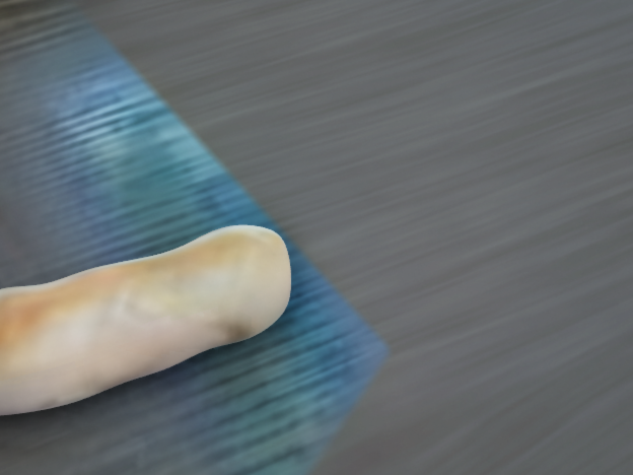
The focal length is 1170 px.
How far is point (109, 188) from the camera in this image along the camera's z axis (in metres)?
0.361

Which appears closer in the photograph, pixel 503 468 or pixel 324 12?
pixel 503 468

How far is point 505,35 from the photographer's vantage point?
1.355 ft

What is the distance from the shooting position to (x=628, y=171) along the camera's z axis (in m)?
0.378

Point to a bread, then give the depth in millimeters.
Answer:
(79, 341), 298 millimeters

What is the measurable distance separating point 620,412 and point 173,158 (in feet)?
0.512

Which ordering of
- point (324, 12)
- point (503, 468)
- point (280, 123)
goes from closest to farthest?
point (503, 468) < point (280, 123) < point (324, 12)

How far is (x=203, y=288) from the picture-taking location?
30.7cm

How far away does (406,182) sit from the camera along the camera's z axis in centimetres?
37.0

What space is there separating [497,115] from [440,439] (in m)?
0.123

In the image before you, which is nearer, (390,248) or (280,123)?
(390,248)

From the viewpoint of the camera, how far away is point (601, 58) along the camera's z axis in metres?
0.409

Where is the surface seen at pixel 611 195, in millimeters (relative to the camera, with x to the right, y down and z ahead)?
(94, -14, 371)

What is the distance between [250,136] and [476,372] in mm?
108

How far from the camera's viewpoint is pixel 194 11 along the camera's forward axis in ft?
1.345

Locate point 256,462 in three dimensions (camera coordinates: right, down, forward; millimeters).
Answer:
(-16, 59, 310)

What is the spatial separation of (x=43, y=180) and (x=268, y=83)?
0.081m

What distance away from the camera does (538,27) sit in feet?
1.365
